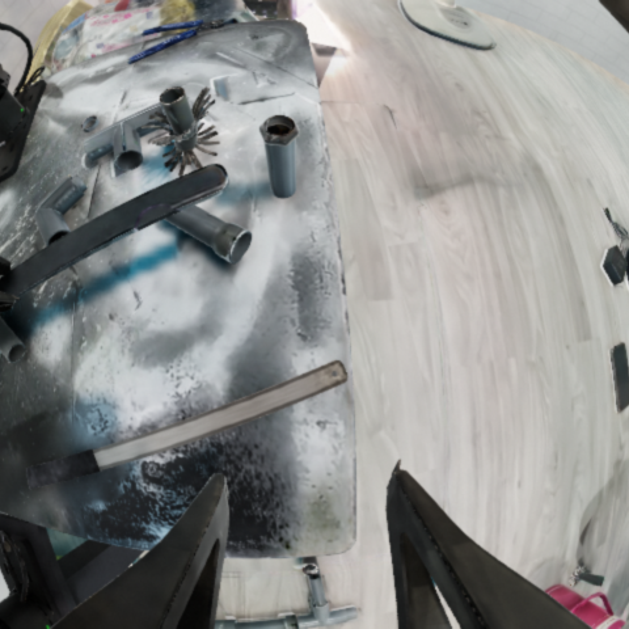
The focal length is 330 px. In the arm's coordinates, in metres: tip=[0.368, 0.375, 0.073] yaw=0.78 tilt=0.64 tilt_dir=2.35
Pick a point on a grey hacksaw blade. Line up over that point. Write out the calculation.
Grey hacksaw blade: pixel (283, 391)
Spot straight below the gripper: (301, 427)
Error right in the picture: about -0.014 m
Error up in the picture: about 0.026 m
Picture right, in the arm's axes = (cos(yaw), sin(yaw)) = (cos(0.78), sin(0.78)) = (0.711, 0.703)
Picture up, in the arm's axes = (-sin(yaw), cos(yaw)) = (-0.703, 0.711)
Move = error right * picture right + error up * picture up = -0.014 * (0.711, 0.703) + 0.026 * (-0.703, 0.711) = (-0.028, 0.009) m
Target = tip + move = (0.368, 0.375) + (-0.028, 0.009) = (0.340, 0.384) m
Length of the move = sqrt((-0.028)^2 + 0.009^2) = 0.029 m
Already lined up (within 0.02 m)? 0.029 >= 0.02, so no
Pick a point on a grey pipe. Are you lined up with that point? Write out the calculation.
Grey pipe: pixel (199, 222)
Spot straight below the gripper: (301, 427)
Error right in the picture: about -0.079 m
Error up in the picture: about 0.147 m
Picture right, in the arm's axes = (cos(yaw), sin(yaw)) = (cos(0.78), sin(0.78)) = (0.711, 0.703)
Picture up, in the arm's axes = (-sin(yaw), cos(yaw)) = (-0.703, 0.711)
Move = error right * picture right + error up * picture up = -0.079 * (0.711, 0.703) + 0.147 * (-0.703, 0.711) = (-0.160, 0.049) m
Target = tip + move = (0.368, 0.375) + (-0.160, 0.049) = (0.208, 0.424) m
Length of the move = sqrt((-0.160)^2 + 0.049^2) = 0.167 m
Lined up (within 0.02 m)? 0.167 >= 0.02, so no
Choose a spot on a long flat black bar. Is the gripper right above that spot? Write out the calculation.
Long flat black bar: pixel (45, 265)
Spot straight below the gripper: (301, 427)
Error right in the picture: about -0.161 m
Error up in the picture: about 0.093 m
Picture right, in the arm's axes = (cos(yaw), sin(yaw)) = (cos(0.78), sin(0.78)) = (0.711, 0.703)
Picture up, in the arm's axes = (-sin(yaw), cos(yaw)) = (-0.703, 0.711)
Move = error right * picture right + error up * picture up = -0.161 * (0.711, 0.703) + 0.093 * (-0.703, 0.711) = (-0.180, -0.047) m
Target = tip + move = (0.368, 0.375) + (-0.180, -0.047) = (0.188, 0.328) m
Length of the move = sqrt((-0.180)^2 + (-0.047)^2) = 0.186 m
Lined up (within 0.02 m)? 0.186 >= 0.02, so no
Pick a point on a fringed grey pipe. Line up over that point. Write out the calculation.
Fringed grey pipe: pixel (184, 123)
Spot straight below the gripper: (301, 427)
Error right in the picture: about -0.098 m
Error up in the picture: about 0.228 m
Picture right, in the arm's axes = (cos(yaw), sin(yaw)) = (cos(0.78), sin(0.78)) = (0.711, 0.703)
Picture up, in the arm's axes = (-sin(yaw), cos(yaw)) = (-0.703, 0.711)
Move = error right * picture right + error up * picture up = -0.098 * (0.711, 0.703) + 0.228 * (-0.703, 0.711) = (-0.230, 0.093) m
Target = tip + move = (0.368, 0.375) + (-0.230, 0.093) = (0.138, 0.468) m
Length of the move = sqrt((-0.230)^2 + 0.093^2) = 0.248 m
Already lined up (within 0.02 m)? 0.248 >= 0.02, so no
